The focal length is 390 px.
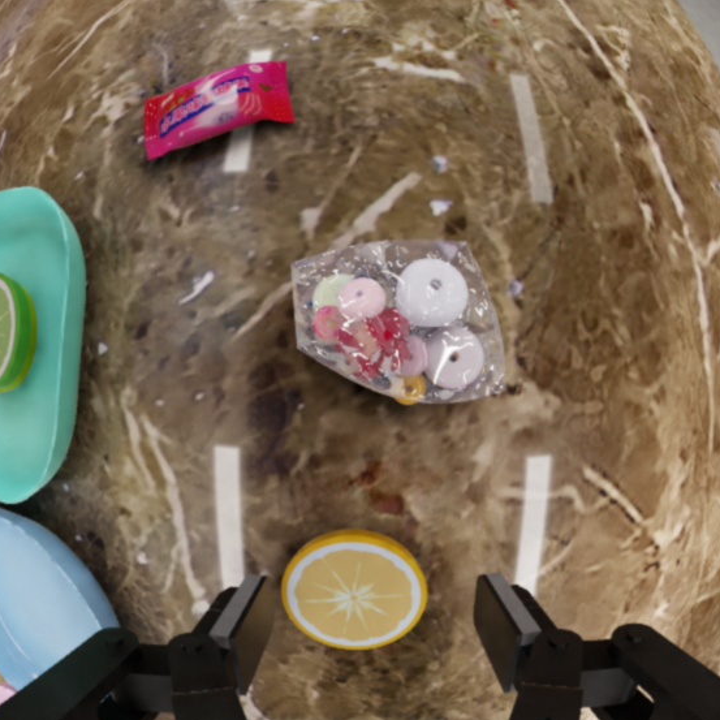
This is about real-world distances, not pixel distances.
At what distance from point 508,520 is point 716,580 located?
0.483ft

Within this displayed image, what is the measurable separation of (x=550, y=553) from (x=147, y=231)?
0.650ft

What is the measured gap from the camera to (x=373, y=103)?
0.130 m

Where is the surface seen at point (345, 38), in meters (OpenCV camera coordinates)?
(-0.007, -0.142, 0.131)

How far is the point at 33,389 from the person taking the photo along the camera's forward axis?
0.127 m

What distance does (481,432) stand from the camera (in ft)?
0.411

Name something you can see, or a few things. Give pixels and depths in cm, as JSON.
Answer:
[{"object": "orange citrus slice", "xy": [349, 576], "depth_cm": 11.7}, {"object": "pink wrapped candy", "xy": [199, 104], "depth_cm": 11.7}]

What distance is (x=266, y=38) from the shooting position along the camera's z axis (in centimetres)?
13.2

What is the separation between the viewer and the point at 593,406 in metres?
0.124

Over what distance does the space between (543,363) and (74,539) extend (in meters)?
0.206

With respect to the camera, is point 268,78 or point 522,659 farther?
point 268,78

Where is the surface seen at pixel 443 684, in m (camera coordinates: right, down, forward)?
(0.034, 0.138, 0.122)

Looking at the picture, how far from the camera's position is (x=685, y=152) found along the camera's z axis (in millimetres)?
126

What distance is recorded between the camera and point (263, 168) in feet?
0.426

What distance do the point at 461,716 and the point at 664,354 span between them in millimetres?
183

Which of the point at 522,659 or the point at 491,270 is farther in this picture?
the point at 491,270

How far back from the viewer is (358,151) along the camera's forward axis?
0.129 metres
